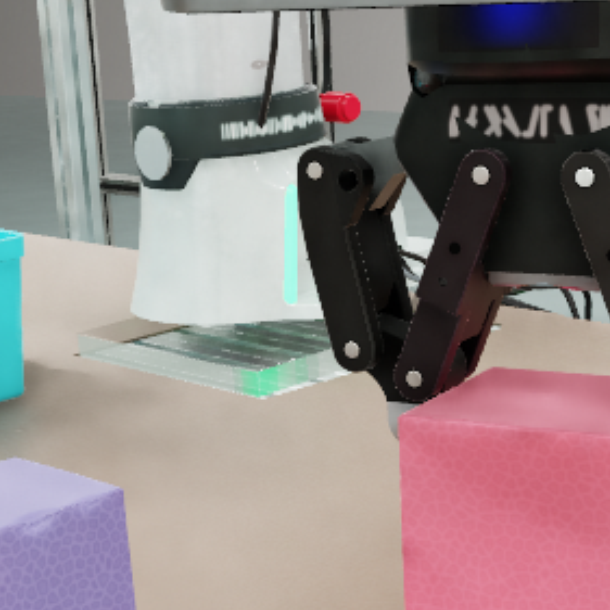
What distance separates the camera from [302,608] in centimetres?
71.6

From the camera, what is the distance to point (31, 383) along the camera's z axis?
3.662 feet

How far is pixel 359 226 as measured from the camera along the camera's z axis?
1.505 feet

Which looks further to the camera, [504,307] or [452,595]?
[504,307]

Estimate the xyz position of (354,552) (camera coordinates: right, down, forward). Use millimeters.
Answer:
(23, 113, 778)

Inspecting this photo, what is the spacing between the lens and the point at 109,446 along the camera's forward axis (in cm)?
96.5

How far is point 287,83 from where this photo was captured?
43.49 inches

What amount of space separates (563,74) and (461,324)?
0.224 feet

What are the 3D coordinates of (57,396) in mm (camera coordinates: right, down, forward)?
(-157, 57, 1080)

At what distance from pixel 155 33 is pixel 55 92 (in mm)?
985

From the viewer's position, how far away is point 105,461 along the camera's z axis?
93.7 centimetres

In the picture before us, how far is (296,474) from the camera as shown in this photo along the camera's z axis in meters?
0.90

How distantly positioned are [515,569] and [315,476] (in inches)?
18.46

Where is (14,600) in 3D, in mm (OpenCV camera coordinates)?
(-82, 83, 477)

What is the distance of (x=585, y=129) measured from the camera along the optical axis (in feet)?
1.37

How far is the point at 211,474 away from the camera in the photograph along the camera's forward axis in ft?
2.96

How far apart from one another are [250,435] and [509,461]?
0.56 metres

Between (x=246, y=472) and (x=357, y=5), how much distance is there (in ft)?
1.87

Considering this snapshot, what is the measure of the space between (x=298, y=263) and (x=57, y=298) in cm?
33.4
